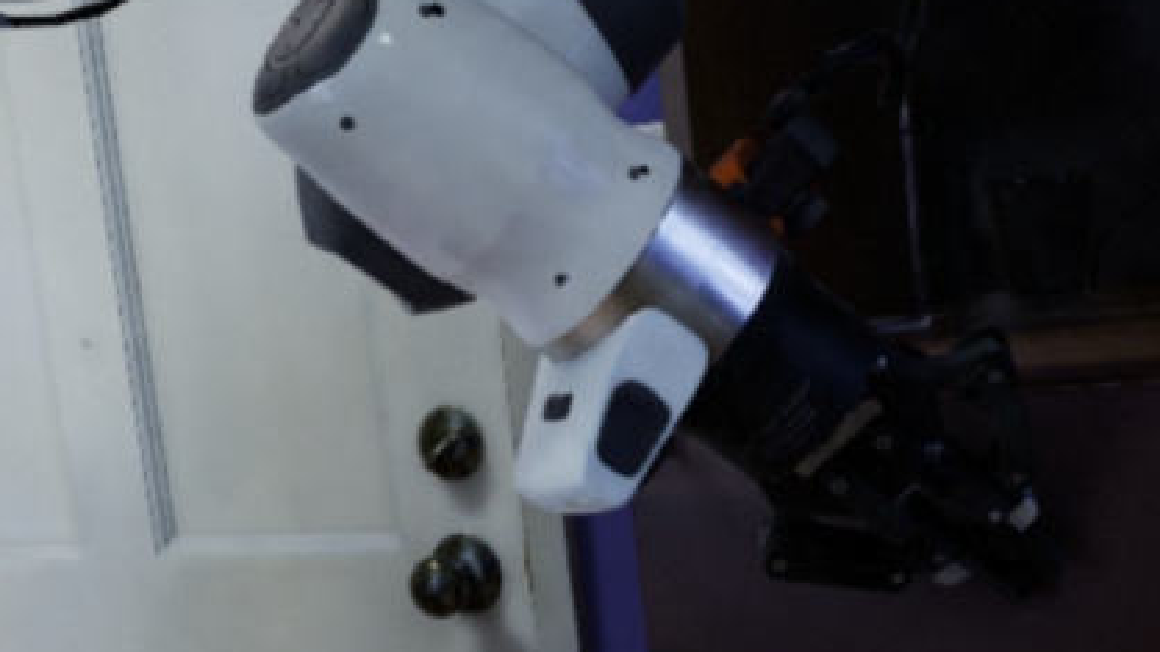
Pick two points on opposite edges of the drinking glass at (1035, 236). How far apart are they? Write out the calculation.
Actual size ~ 6.2 cm
Edge pixels: (994, 241), (1093, 230)
Size in pixels = sqrt((1093 - 994)**2 + (241 - 230)**2) = 100 px
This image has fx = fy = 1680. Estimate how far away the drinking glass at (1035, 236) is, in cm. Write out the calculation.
Depth = focal length * actual size / size in pixels = 1680 * 6.2 / 100 = 104.2 cm
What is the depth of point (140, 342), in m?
1.567
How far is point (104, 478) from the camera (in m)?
1.603
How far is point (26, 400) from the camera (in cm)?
165.1
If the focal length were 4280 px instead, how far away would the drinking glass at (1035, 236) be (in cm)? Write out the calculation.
Depth = focal length * actual size / size in pixels = 4280 * 6.2 / 100 = 265.4 cm
